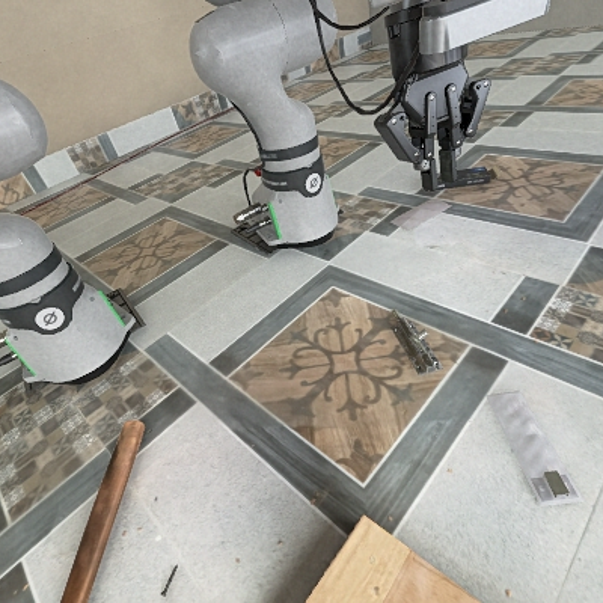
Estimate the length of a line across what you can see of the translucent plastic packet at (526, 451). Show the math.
True size ≈ 3.8 cm
Edge pixels: (515, 458), (548, 441)
Size in pixels = √((548 − 515)² + (458 − 441)²) = 37 px
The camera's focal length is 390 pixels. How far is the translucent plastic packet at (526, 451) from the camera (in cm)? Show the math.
Depth = focal length × true size ÷ size in pixels = 390 × 3.8 ÷ 37 = 40.1 cm
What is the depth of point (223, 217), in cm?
98.3
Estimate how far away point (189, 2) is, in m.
1.605
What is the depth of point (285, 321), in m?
0.641
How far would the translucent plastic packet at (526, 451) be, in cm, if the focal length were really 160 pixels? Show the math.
Depth = focal length × true size ÷ size in pixels = 160 × 3.8 ÷ 37 = 16.4 cm
